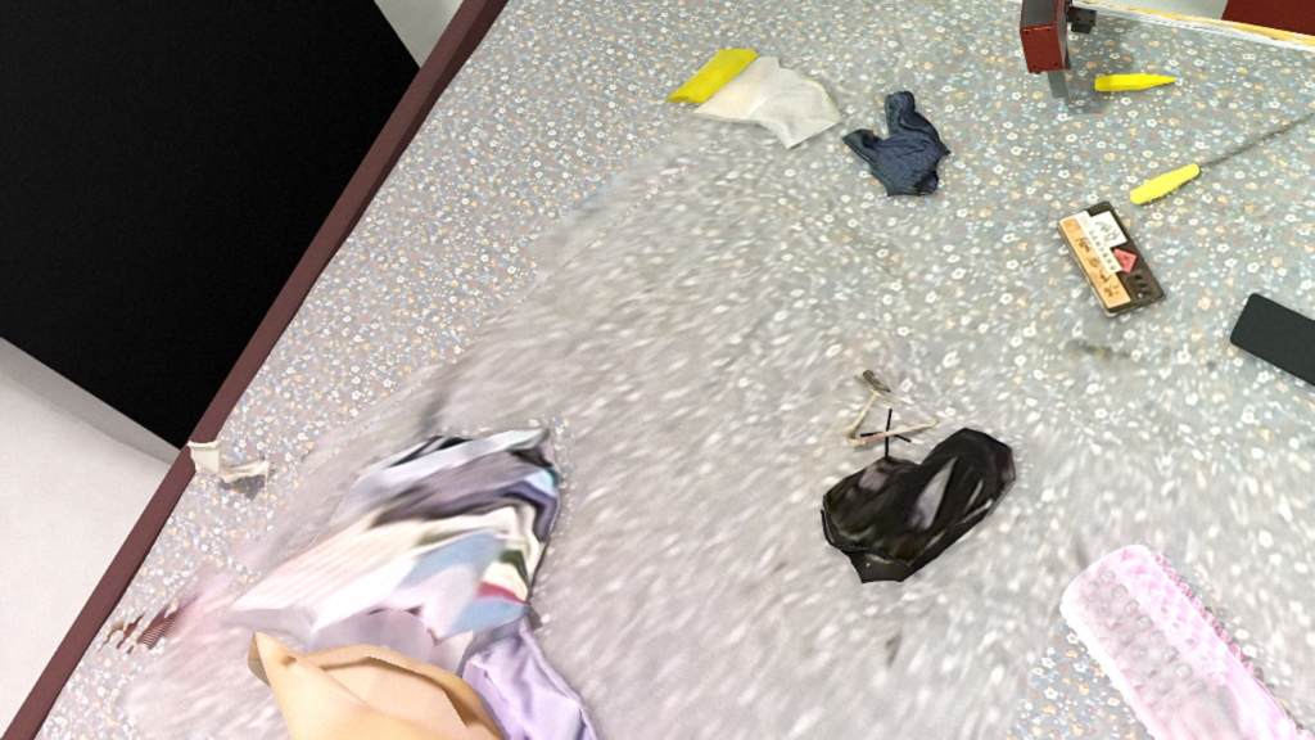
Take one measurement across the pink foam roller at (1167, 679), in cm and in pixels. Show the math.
Real size: about 12.0 cm
Opposite edges: (1133, 709), (1225, 632)
Size in the image = sqrt((1225 - 1133)^2 + (709 - 632)^2) = 120 px
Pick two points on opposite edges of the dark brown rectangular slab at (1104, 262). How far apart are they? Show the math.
Real size: about 7.6 cm
Opposite edges: (1082, 275), (1136, 245)
Size in the image = sqrt((1136 - 1082)^2 + (275 - 245)^2) = 62 px
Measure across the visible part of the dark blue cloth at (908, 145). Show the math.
Real size: about 11.4 cm
Opposite edges: (872, 175), (933, 125)
Size in the image = sqrt((933 - 872)^2 + (175 - 125)^2) = 79 px
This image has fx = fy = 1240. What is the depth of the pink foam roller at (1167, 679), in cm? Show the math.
Distance = focal length * real size / size in the image = 1240 * 12.0 / 120 = 124.0 cm
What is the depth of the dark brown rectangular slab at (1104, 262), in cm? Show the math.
Distance = focal length * real size / size in the image = 1240 * 7.6 / 62 = 152.0 cm
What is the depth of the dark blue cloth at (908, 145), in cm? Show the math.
Distance = focal length * real size / size in the image = 1240 * 11.4 / 79 = 178.9 cm
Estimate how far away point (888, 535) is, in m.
1.453
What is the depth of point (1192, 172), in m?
1.579
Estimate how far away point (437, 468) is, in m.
1.660
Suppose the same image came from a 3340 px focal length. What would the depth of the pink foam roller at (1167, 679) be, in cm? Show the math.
Distance = focal length * real size / size in the image = 3340 * 12.0 / 120 = 334.0 cm
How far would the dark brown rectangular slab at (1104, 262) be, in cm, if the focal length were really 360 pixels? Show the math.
Distance = focal length * real size / size in the image = 360 * 7.6 / 62 = 44.1 cm
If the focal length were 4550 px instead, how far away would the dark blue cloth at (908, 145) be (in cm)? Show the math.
Distance = focal length * real size / size in the image = 4550 * 11.4 / 79 = 656.6 cm
